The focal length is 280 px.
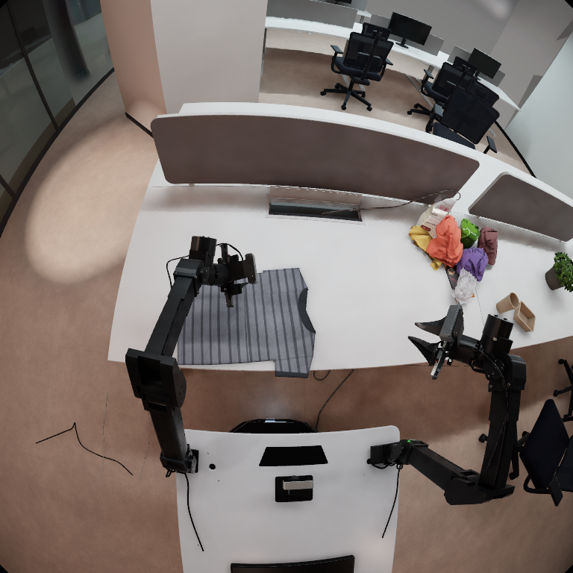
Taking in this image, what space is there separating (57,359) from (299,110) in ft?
7.02

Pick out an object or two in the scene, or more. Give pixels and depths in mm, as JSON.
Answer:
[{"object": "tray", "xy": [527, 316], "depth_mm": 974}, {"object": "cable hatch lid", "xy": [302, 198], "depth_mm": 1047}, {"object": "plant", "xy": [561, 277], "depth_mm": 970}, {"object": "red cloth", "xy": [451, 252], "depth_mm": 960}, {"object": "chair", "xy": [533, 453], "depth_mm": 938}, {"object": "printed plastic bag", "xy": [425, 223], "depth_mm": 1006}]

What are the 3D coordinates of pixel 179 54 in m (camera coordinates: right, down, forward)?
(-0.740, -1.601, 1.322)

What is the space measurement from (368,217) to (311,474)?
948mm

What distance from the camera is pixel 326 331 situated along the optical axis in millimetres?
850

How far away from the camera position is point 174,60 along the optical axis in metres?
1.34

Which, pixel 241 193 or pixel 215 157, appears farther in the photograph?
pixel 241 193

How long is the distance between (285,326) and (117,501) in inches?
59.94

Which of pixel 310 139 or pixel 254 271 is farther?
pixel 310 139

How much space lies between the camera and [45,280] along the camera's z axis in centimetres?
149.6

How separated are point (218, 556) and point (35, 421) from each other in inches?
61.84

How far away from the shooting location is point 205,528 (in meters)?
0.56

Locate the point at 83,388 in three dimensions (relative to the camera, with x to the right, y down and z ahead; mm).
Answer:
(-1245, 624, 1282)

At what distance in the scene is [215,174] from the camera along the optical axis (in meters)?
0.96

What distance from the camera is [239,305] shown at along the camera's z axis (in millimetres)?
843

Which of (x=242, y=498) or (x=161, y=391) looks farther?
(x=242, y=498)

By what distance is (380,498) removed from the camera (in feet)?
2.12

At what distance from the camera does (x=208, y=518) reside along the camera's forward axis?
574mm
